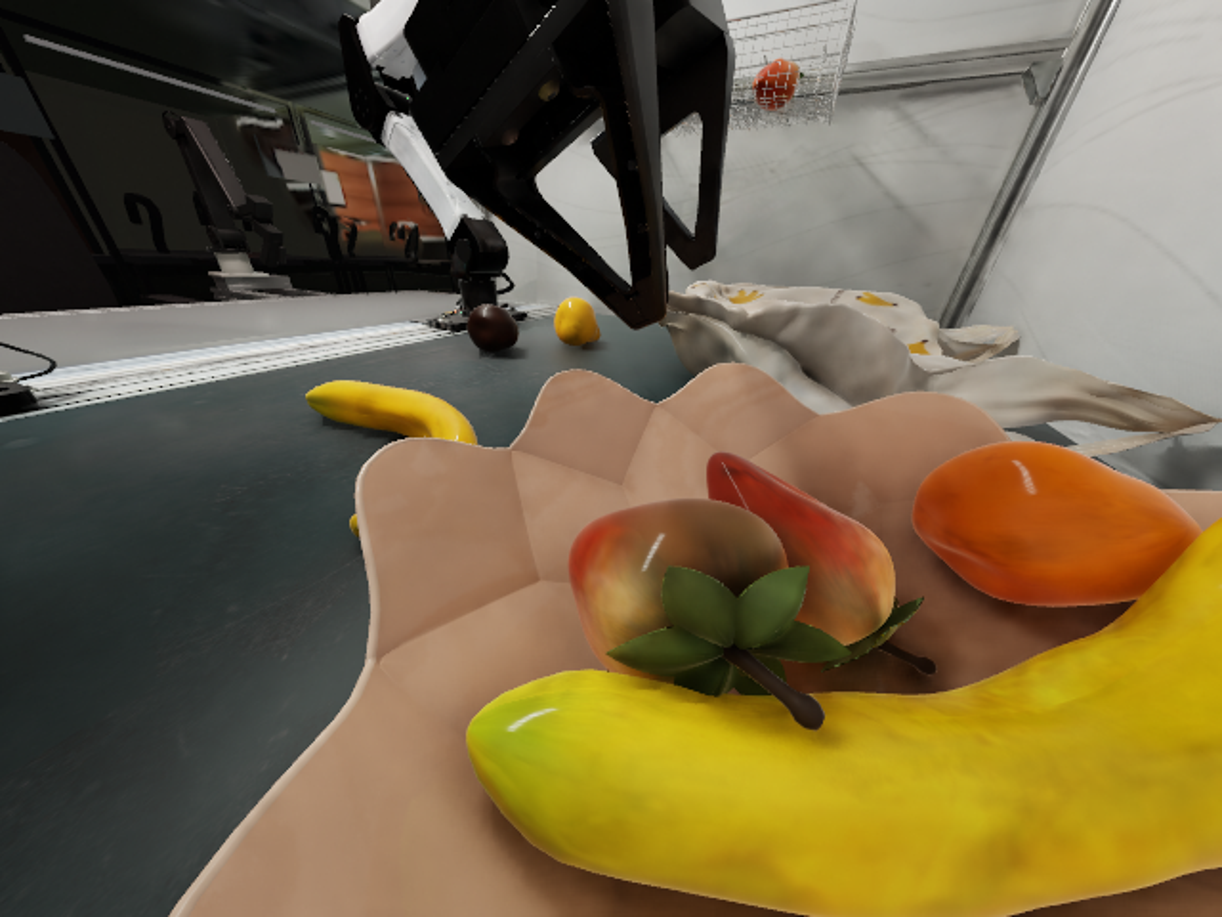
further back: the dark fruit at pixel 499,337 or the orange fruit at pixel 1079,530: the dark fruit
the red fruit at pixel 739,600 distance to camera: 0.065 m
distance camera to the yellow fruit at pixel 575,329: 0.521 m
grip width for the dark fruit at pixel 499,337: 0.060 m
